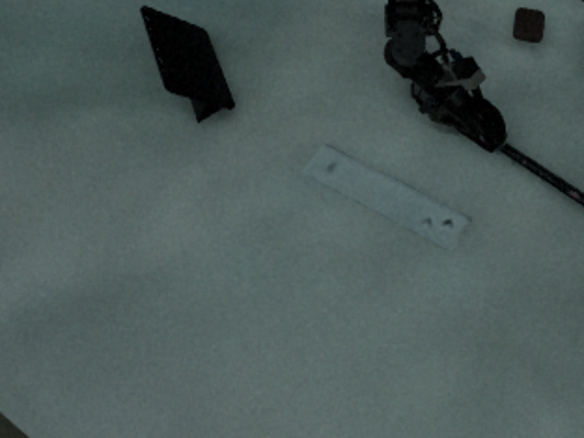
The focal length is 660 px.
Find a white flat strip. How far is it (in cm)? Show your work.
Location: (396, 196)
Edge pixels: (313, 158), (462, 235)
Size in pixels = sqrt((462 - 313)**2 + (235 - 158)**2) = 168 px
True size ~ 29.2 cm
Distance = focal length * true size / size in pixels = 660 * 29.2 / 168 = 114.7 cm
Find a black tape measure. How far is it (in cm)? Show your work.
Location: (472, 110)
Edge pixels: (461, 106), (504, 141)
Size in pixels = sqrt((504 - 461)**2 + (141 - 106)**2) = 55 px
True size ~ 9.6 cm
Distance = focal length * true size / size in pixels = 660 * 9.6 / 55 = 115.2 cm
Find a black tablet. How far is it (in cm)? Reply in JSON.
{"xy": [174, 58], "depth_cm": 118.5}
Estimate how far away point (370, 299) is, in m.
1.005
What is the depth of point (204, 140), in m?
1.189
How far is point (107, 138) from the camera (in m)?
1.200
